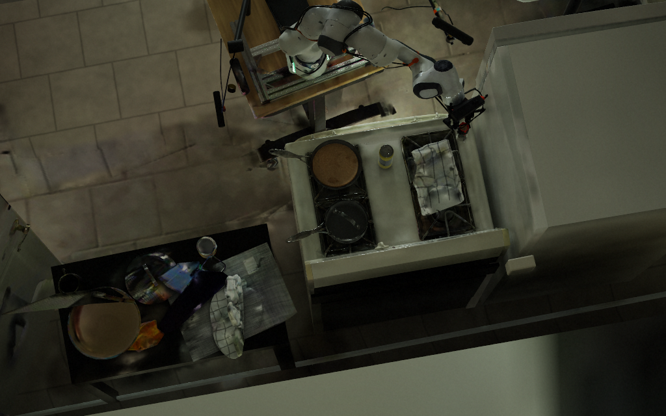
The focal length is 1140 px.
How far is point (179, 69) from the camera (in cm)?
565.6
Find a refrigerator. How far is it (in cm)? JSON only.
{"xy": [525, 36], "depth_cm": 404.7}
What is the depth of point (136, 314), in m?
4.465
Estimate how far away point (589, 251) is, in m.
4.449
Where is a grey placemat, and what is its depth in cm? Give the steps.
Pixel: (263, 313)
Edges: (240, 253), (271, 327)
Span in pixels = √((271 - 240)² + (327 - 253)²) = 80 px
Actual span ≈ 33.1 cm
Distance = focal length × actual span / span in pixels = 1140 × 33.1 / 80 = 471.7 cm
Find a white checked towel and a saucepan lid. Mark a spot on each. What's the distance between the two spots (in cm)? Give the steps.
White checked towel: at (446, 194), depth ≈ 450.4 cm
Saucepan lid: at (352, 218), depth ≈ 438.4 cm
Difference across the image ≈ 38.5 cm
Depth difference = 450.4 - 438.4 = 12.0 cm
Straight-line distance = √(difference across the image² + depth difference²) = √(38.5² + 12.0²) = 40.3 cm
